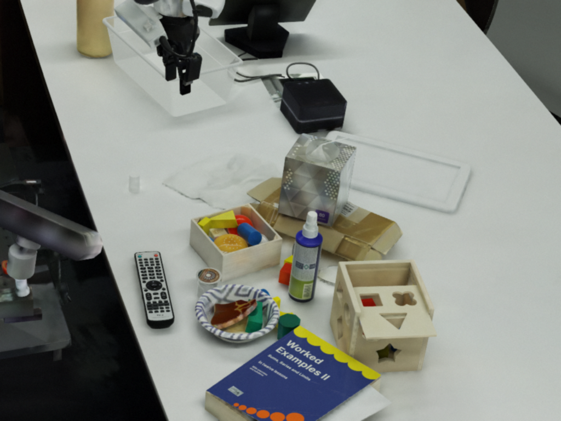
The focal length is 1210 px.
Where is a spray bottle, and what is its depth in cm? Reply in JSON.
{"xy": [304, 286], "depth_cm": 224.0}
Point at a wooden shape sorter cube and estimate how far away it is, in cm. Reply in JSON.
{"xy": [416, 329], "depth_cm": 203.0}
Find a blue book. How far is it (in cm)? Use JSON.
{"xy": [267, 388], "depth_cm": 199.7}
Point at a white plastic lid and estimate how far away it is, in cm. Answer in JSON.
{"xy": [371, 169], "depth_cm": 265.8}
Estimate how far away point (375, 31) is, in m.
3.228
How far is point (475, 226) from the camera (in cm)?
252.3
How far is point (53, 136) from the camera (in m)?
3.998
